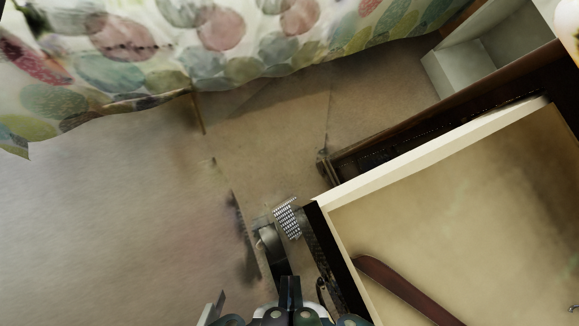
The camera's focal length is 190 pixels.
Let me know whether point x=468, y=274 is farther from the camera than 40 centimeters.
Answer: No
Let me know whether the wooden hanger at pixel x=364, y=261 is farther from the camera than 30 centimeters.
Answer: No
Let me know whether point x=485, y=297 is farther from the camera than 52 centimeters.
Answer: No
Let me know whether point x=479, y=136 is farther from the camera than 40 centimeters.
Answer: No
